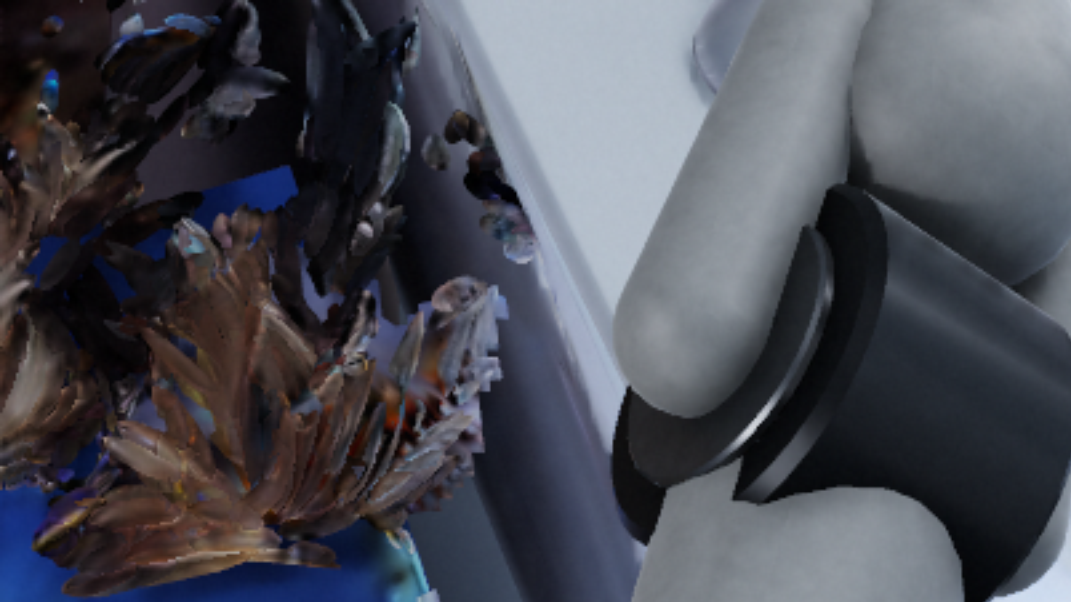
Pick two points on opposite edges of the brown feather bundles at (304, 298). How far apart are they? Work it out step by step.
Physical span ≈ 18.5 cm
Endpoints: (40, 298), (505, 298)
Span in the image = 505 - 40 = 465 px
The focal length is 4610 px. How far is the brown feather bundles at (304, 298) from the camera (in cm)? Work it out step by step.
Distance from the camera = focal length * physical span / span in the image = 4610 * 18.5 / 465 = 183.4 cm
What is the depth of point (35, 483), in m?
1.835
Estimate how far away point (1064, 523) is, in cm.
100.1
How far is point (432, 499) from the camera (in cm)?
181.2
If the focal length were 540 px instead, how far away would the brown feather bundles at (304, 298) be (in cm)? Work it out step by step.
Distance from the camera = focal length * physical span / span in the image = 540 * 18.5 / 465 = 21.5 cm
